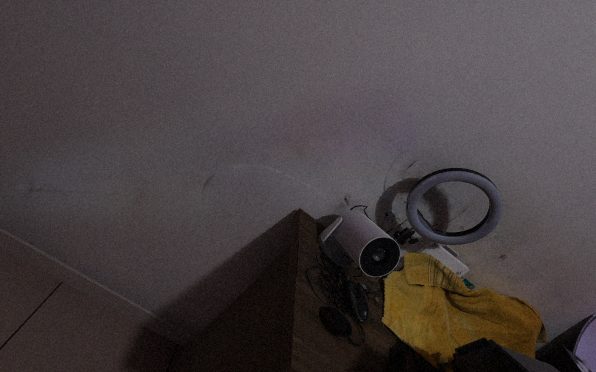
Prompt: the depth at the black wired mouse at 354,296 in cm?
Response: around 75.6 cm

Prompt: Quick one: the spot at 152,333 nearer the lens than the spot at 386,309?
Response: no

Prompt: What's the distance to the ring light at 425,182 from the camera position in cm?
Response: around 81.3 cm

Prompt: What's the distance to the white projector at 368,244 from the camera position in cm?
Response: around 73.0 cm

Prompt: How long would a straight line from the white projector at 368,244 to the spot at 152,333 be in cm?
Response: around 90.8 cm

